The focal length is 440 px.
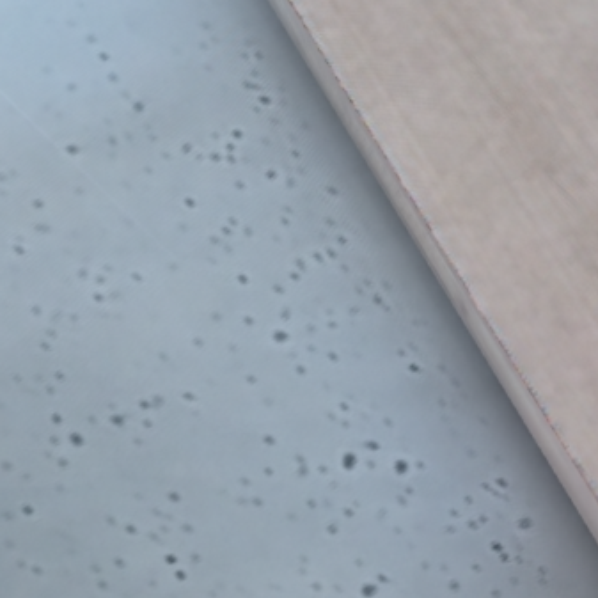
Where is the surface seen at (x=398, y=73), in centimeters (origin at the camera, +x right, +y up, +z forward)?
(3.4, 5.8, 14.7)

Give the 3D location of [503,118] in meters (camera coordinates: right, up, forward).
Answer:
(0.060, 0.046, 0.131)

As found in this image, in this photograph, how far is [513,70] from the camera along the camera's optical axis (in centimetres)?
13.7

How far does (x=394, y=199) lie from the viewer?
0.145 m

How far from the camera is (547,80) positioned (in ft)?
0.435

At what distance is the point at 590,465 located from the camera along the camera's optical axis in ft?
0.273

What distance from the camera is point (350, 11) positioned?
0.526 feet

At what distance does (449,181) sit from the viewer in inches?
5.01

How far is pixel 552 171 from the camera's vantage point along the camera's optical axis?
120 mm

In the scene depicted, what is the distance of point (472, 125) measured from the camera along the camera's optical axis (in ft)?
0.436

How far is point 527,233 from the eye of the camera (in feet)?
0.375

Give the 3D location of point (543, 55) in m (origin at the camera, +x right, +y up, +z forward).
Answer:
(0.073, 0.064, 0.136)
